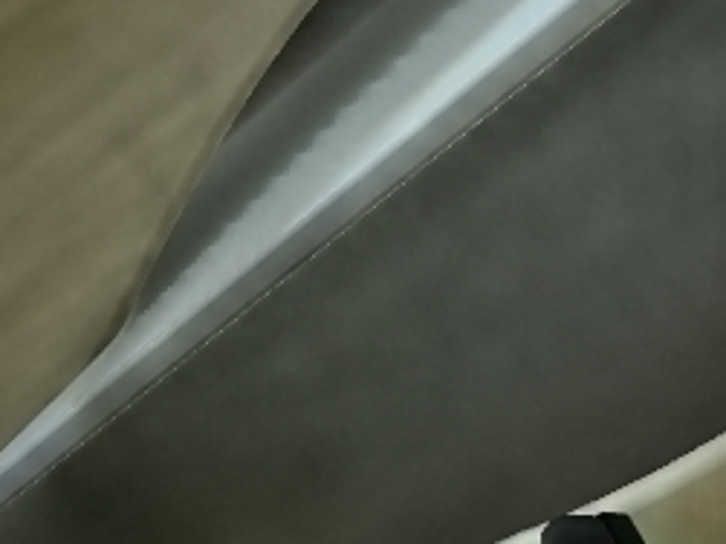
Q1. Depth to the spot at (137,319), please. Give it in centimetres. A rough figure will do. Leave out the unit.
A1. 20

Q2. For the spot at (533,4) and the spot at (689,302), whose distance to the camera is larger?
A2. spot at (689,302)

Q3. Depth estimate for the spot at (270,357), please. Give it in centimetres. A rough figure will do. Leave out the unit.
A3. 24

